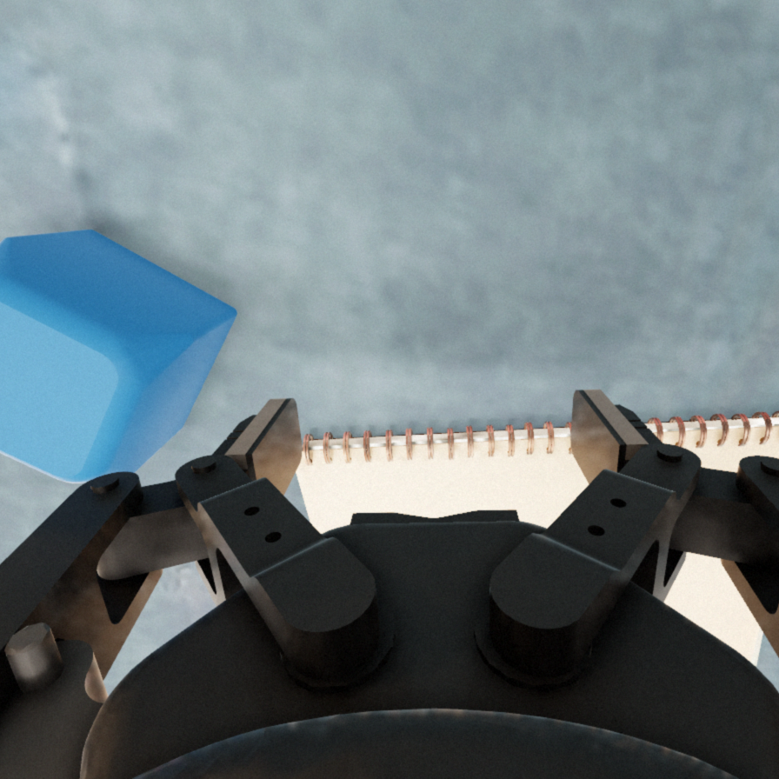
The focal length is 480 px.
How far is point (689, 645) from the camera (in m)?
0.061
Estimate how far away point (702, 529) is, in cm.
9.9
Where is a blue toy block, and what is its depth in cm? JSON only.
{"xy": [53, 356], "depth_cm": 13.5}
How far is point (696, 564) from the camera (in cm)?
21.7
